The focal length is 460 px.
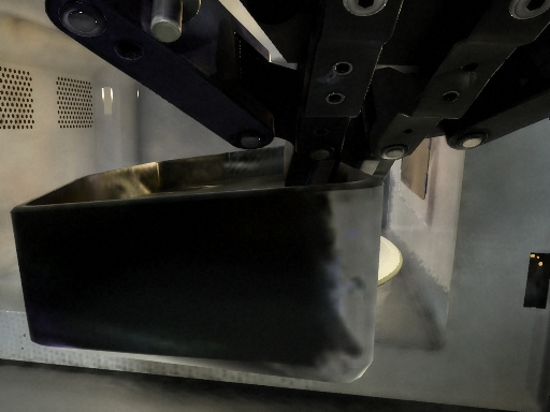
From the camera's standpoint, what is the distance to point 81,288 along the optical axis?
135 millimetres

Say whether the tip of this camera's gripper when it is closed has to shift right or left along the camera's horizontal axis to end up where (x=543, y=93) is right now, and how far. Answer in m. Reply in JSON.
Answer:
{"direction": "right", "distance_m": 0.040}

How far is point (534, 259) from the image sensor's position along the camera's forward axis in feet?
0.733

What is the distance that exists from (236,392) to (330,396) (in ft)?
0.176

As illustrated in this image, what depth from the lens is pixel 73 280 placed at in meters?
0.135

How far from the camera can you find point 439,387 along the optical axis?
0.236 m

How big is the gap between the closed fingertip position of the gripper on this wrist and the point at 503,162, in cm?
9.9

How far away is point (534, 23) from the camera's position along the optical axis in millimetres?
72

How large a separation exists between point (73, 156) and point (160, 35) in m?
0.375

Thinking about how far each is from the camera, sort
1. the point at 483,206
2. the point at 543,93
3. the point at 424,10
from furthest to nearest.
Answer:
the point at 483,206 > the point at 543,93 > the point at 424,10

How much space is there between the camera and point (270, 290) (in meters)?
0.117

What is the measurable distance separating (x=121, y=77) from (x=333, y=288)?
1.389ft

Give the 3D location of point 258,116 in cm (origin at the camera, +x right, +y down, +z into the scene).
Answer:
(-0.4, -2.1, 10.7)

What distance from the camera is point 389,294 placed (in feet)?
1.000

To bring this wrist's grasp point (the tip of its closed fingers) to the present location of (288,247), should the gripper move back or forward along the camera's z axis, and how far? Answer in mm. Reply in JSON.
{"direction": "back", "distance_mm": 54}

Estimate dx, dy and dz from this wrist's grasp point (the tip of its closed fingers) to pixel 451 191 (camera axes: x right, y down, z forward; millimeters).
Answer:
(71, 1, 67)

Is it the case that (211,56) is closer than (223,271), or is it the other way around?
(211,56)

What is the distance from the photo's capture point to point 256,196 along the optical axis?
113mm

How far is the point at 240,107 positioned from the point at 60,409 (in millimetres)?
221

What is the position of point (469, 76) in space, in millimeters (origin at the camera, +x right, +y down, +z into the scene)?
(37, -24, 87)

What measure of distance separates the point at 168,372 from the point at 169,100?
196 millimetres

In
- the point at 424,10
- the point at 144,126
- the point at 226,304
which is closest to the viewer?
the point at 424,10

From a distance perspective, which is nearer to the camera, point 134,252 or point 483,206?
point 134,252

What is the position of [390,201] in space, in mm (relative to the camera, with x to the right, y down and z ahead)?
(117, -5, 471)

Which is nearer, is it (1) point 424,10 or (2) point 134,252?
(1) point 424,10

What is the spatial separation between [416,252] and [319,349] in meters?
0.220

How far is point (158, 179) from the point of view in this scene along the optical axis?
0.257 meters
